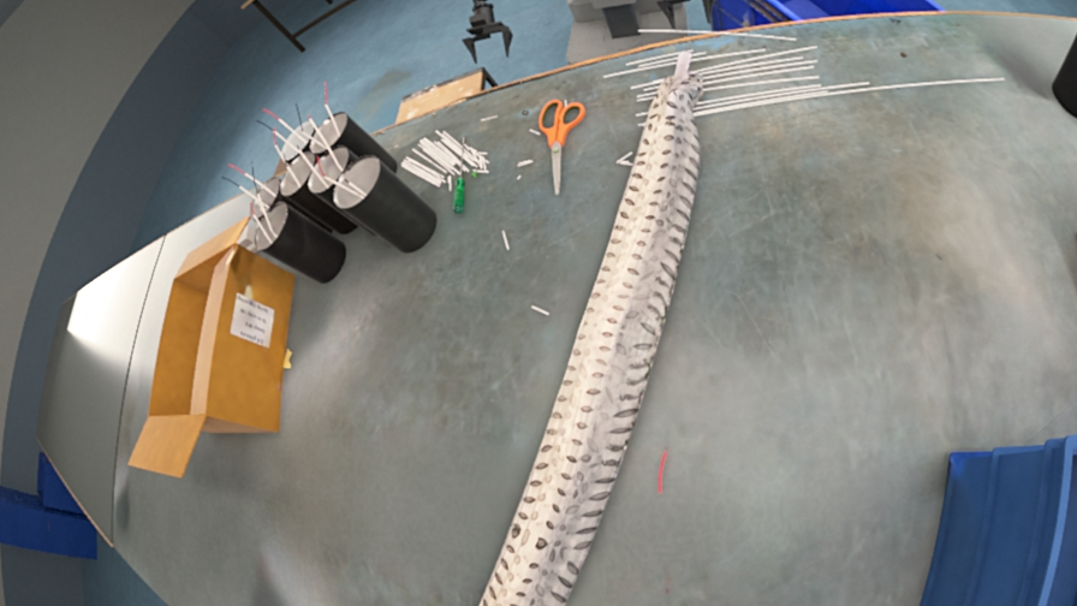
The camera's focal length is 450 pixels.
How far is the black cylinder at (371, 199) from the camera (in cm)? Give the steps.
Real size ≈ 9.2 cm
Endpoints: (355, 219), (395, 174)
Size in the image = √((395 − 355)² + (219 − 174)²) = 60 px
Distance from the camera = focal length × real size ÷ size in the image = 450 × 9.2 ÷ 60 = 69.0 cm
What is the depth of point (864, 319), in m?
0.429
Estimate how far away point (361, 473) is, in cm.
61.0
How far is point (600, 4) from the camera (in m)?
1.463
